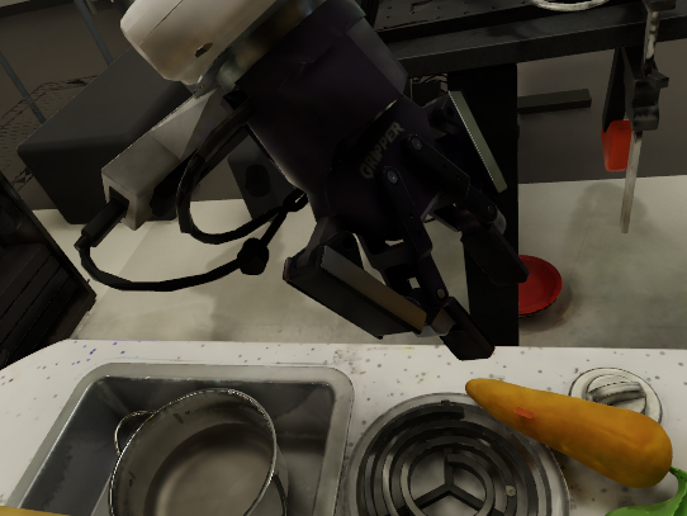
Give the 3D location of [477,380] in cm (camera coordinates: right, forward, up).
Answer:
(8.5, 34.4, -7.8)

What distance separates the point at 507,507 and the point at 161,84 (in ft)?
5.52

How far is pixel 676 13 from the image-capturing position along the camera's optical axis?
0.42 meters

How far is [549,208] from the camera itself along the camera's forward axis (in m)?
1.33

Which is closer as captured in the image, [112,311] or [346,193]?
[346,193]

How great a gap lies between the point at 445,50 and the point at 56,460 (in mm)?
476

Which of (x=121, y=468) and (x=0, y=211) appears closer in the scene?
(x=121, y=468)

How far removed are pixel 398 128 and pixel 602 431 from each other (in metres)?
0.20

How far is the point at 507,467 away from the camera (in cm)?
32.1

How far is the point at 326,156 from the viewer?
21.6 cm

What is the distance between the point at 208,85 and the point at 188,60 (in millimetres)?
76

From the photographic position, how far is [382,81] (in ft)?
0.70

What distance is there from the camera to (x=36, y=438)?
43.4 centimetres

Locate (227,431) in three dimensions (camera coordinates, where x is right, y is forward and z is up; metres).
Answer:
(-0.103, 0.469, -0.153)

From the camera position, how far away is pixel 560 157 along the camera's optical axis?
1465mm

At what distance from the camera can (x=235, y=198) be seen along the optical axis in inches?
66.19

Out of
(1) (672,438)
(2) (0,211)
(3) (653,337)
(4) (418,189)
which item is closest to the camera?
(4) (418,189)
